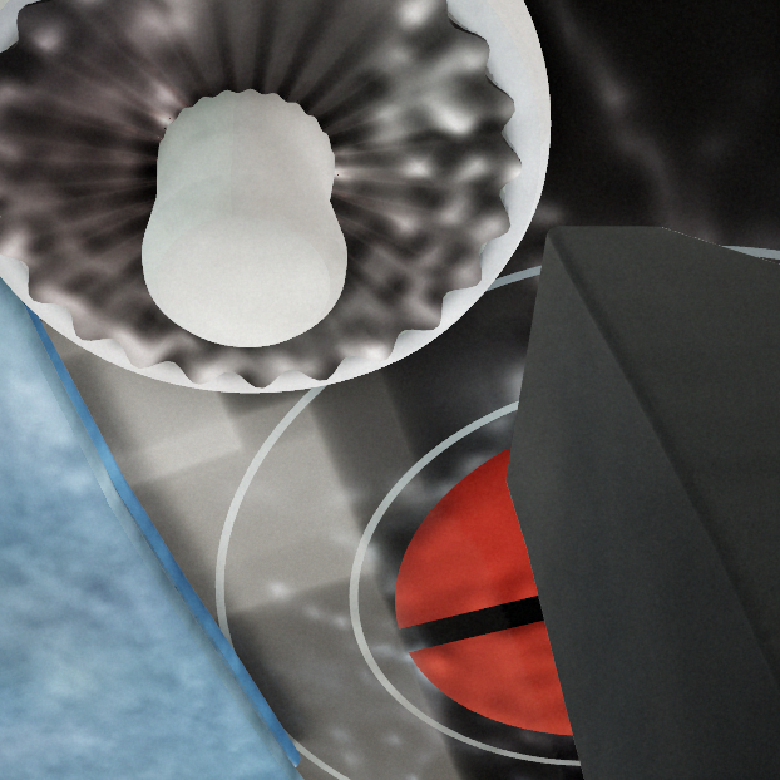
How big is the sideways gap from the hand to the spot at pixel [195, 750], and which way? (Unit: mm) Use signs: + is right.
-4
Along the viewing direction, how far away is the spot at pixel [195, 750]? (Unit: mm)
157
